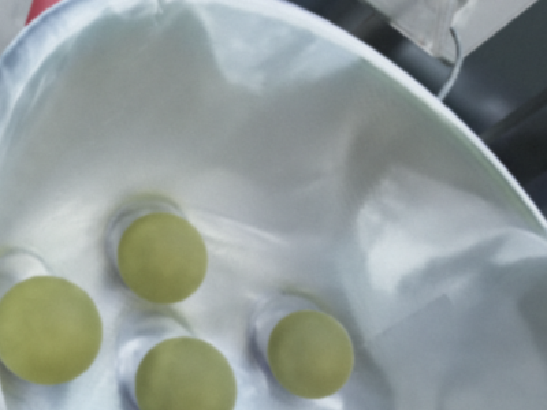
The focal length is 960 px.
What distance separates the yellow-green ball seen at 45,336 from the camera? [mm] Number only.
Answer: 274
What distance separates the spot at pixel 34,351 from the camera? [mm] Number only.
Answer: 274
What distance separates the spot at pixel 85,81 from the camera? [mm] Number only.
Answer: 272
What distance separates the spot at pixel 197,167 from the camera? [mm] Number only.
Answer: 351
What distance separates the spot at pixel 415,305 from the camera? [mm] Number only.
Answer: 377
